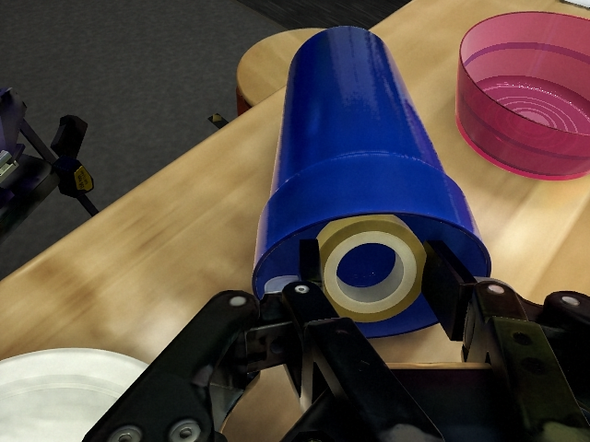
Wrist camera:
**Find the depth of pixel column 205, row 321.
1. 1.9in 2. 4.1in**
2.

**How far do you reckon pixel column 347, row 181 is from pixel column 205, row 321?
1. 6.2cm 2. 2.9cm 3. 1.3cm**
1.

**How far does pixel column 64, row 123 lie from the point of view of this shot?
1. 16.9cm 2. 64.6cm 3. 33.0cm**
2.

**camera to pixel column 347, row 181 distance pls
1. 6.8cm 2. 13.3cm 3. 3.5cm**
2.

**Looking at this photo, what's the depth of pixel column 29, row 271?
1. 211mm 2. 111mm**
1.

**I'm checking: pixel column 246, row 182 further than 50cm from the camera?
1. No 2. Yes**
1.

